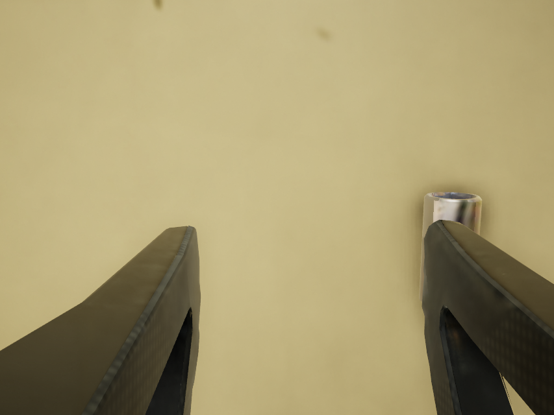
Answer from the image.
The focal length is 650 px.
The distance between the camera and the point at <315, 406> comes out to one hundred sixty-six millimetres.
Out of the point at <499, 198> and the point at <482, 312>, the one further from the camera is the point at <499, 198>.
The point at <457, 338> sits one hundred millimetres from the camera.
